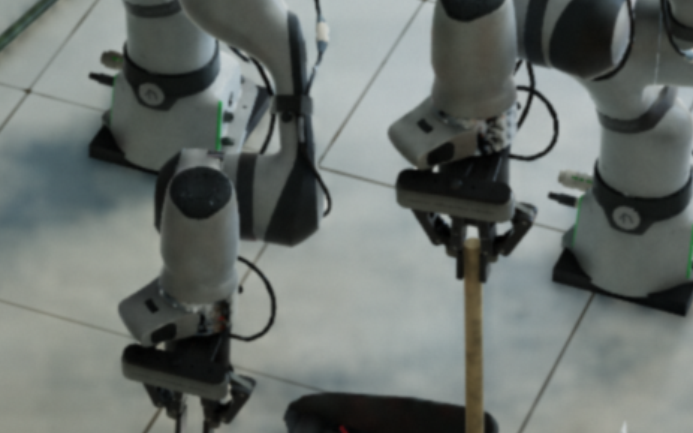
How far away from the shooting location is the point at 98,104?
4921mm

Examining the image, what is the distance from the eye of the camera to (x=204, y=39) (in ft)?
15.445

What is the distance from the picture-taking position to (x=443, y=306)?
4.623 m

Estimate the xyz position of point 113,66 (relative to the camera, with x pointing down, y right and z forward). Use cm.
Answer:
(-19.2, -30.0, 488.2)

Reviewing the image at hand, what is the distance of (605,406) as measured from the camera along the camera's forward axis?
448.9 centimetres

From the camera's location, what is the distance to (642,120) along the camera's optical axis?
449.0 cm

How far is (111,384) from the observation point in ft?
14.721

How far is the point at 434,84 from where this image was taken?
388.9 centimetres

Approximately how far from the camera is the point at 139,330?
4179mm

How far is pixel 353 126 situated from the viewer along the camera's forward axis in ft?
16.083
